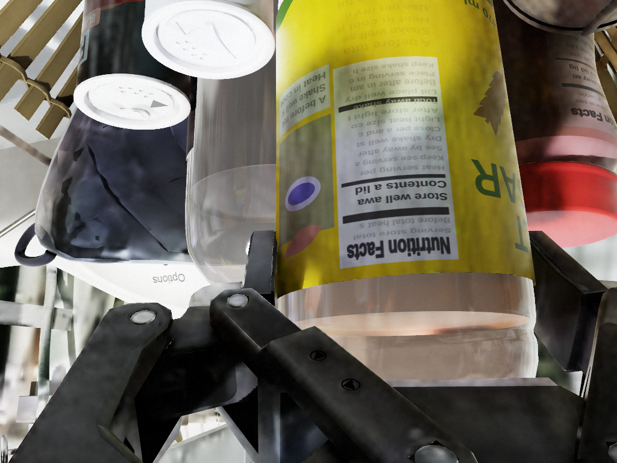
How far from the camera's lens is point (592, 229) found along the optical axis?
0.26m

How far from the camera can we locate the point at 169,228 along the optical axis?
13.55 inches

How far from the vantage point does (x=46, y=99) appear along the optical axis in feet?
0.84

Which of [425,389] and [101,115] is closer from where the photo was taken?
[425,389]

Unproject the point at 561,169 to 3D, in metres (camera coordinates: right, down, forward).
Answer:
(0.100, -0.024, 0.235)

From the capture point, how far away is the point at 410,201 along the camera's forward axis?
0.13 m

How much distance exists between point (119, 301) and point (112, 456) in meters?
0.81

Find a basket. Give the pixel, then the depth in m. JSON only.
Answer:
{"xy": [60, 62], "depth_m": 0.254}

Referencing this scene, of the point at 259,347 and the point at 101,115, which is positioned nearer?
the point at 259,347

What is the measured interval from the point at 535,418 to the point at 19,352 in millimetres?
1074

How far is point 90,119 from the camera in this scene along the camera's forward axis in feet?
0.90

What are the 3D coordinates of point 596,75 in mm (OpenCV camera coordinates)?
(126, -68, 260)

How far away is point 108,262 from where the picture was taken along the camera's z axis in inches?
12.60

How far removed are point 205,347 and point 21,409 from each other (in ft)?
3.15

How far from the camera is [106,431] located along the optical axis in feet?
0.28

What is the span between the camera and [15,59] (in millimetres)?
234

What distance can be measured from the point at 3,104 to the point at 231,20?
1.095 ft

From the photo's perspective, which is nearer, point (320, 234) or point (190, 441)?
point (320, 234)
